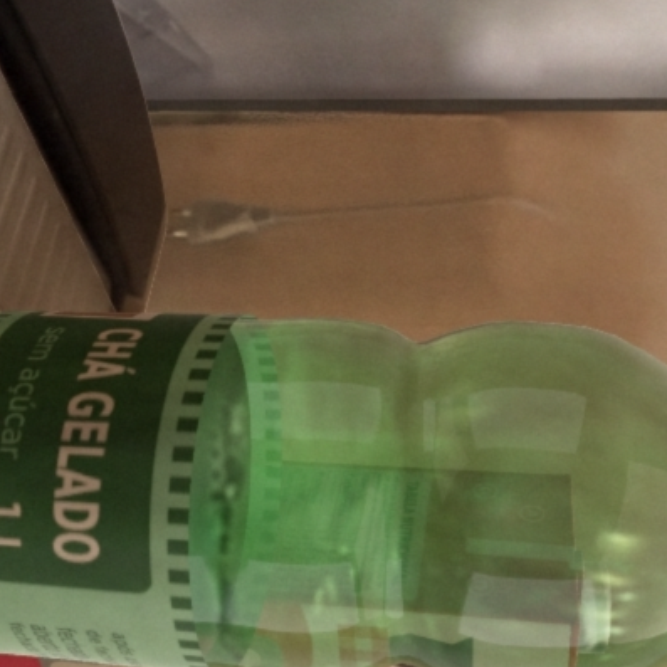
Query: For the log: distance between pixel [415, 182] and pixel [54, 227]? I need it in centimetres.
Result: Around 23.9 centimeters.
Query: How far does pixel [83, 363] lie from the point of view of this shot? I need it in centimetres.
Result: Close to 21.8 centimeters.
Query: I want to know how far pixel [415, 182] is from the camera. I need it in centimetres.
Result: 59.2 centimeters or so.
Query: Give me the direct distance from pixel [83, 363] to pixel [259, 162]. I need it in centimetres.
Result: The distance is about 40.7 centimeters.
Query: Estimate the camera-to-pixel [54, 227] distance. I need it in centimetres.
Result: It's 41.6 centimeters away.
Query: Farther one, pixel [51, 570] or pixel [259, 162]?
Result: Farther: pixel [259, 162]
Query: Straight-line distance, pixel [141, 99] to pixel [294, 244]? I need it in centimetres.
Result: Roughly 12.7 centimeters.
